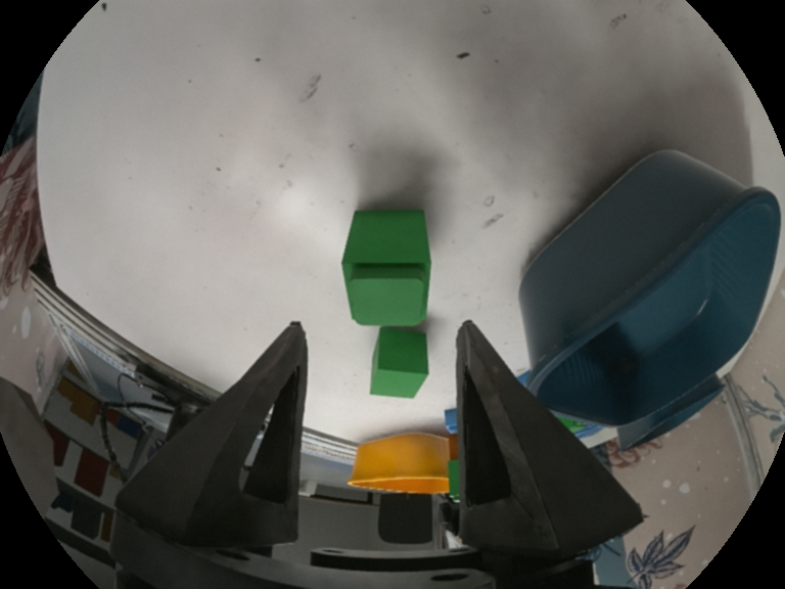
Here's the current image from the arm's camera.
Input: Give me the width of the green notched toy brick at (383, 289), please.
Output: 31 mm or so.
Input: Pick the nearer of the dark blue container at (625, 298) and the yellow container at (408, 452).
Output: The dark blue container is in front.
Input: What's your best estimate of how long the green notched toy brick at (383, 289) is?
Output: Looks like 51 mm.
Input: Which lies at a shorter distance from the camera: the green notched toy brick at (383, 289) or the green toy brick at (411, 365)?
Output: The green notched toy brick is closer to the camera.
